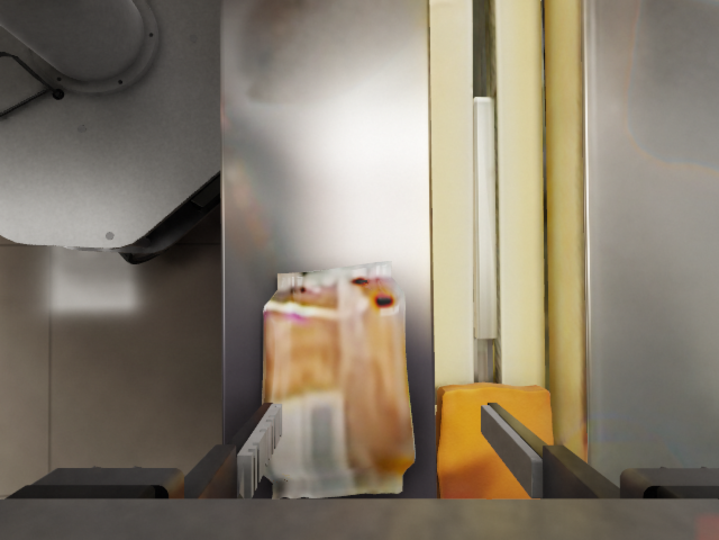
Work out how far the wrapped bread packet at [307, 329] is from the camera's viewpoint. I need it in millimeters. Leave out the unit.
Answer:
184
Work out how far the spot at pixel [91, 61] is from the camera's viewpoint. I need it in millimeters. Leave out the unit.
Answer:
546
Work out how far the spot at pixel [412, 321] is from the camera's viewpoint. I need it in millimeters. Leave out the unit.
Answer:
212
Work out how far the spot at pixel [25, 520] is from the camera's viewpoint. I need it in millimeters. Leave out the unit.
Answer:
54
Work out how far the spot at pixel [340, 386] is from the camera's viewpoint. I need it in millimeters. Leave out the unit.
Answer:
181
Work out how far the spot at pixel [490, 466] is from the camera's viewpoint. I need it in millimeters. Leave out the unit.
Answer:
224
The spot at pixel [680, 338] is less than 100 mm from camera, true? Write 1 for yes and 0 for no.
Answer:
0
